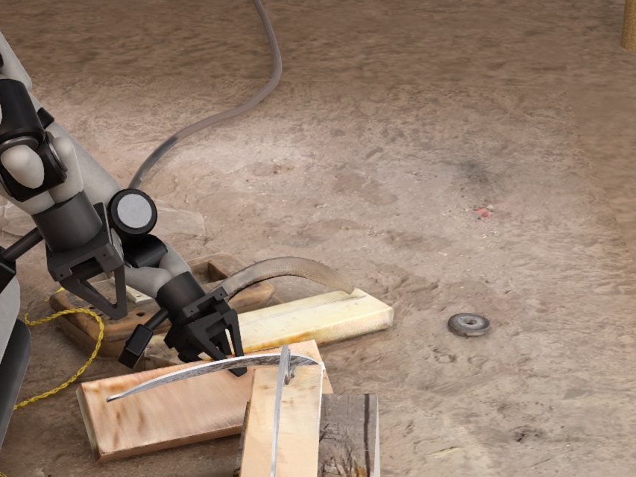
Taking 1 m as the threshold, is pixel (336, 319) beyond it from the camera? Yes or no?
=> Yes
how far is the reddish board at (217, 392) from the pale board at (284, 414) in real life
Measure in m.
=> 0.20
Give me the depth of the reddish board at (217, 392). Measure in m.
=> 2.01
